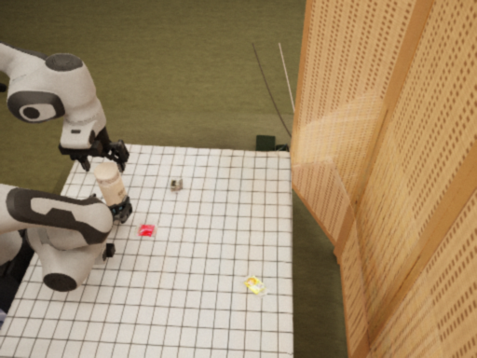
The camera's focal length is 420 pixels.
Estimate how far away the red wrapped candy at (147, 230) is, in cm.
124.0
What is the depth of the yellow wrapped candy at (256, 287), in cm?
113.1
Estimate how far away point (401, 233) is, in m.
1.08
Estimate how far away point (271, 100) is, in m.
2.70
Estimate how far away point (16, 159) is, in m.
2.39
